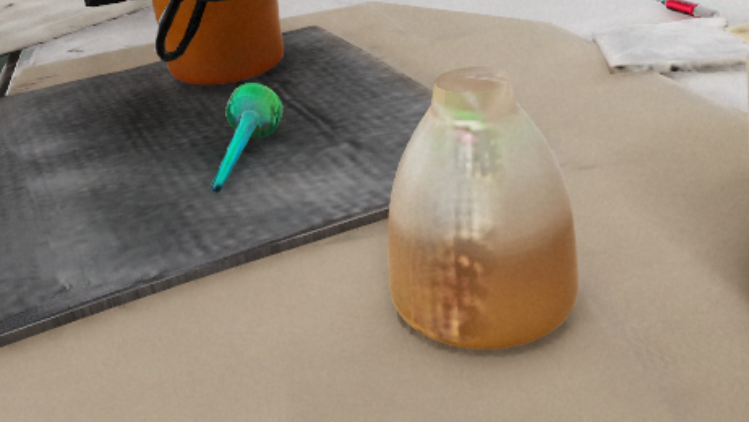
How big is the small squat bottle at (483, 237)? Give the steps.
Actual size ≈ 9.4 cm
Edge pixels: (483, 66), (483, 348)
Apparent size = 348 − 66 = 282 px
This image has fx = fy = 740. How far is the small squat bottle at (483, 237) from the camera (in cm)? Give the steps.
Distance = focal length × actual size ÷ apparent size = 740 × 9.4 ÷ 282 = 24.7 cm
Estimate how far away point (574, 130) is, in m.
0.400
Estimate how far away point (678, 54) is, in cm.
46.5
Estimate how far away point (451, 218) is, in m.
0.237
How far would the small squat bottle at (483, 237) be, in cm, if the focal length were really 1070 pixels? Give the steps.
Distance = focal length × actual size ÷ apparent size = 1070 × 9.4 ÷ 282 = 35.7 cm
